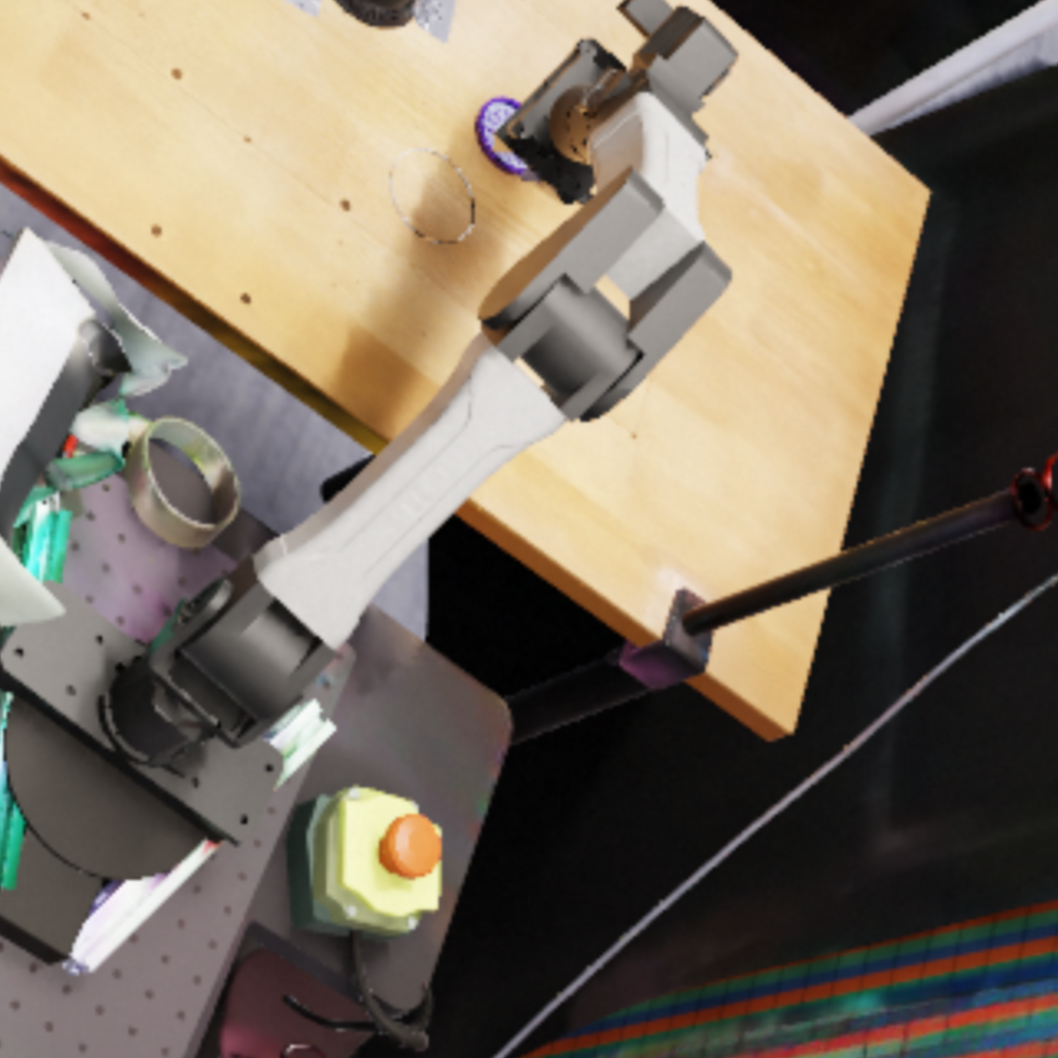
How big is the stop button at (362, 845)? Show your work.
Physical size ≈ 9.3 cm
Edges: (357, 929), (366, 788)
Size in the image = √((366 − 357)² + (929 − 788)²) = 141 px
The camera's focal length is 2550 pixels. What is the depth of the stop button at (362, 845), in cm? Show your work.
Depth = focal length × physical size / size in the image = 2550 × 9.3 / 141 = 168.2 cm
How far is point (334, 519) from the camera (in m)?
1.493
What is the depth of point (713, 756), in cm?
233.1
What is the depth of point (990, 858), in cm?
200.2
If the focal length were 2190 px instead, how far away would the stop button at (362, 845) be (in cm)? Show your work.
Depth = focal length × physical size / size in the image = 2190 × 9.3 / 141 = 144.4 cm
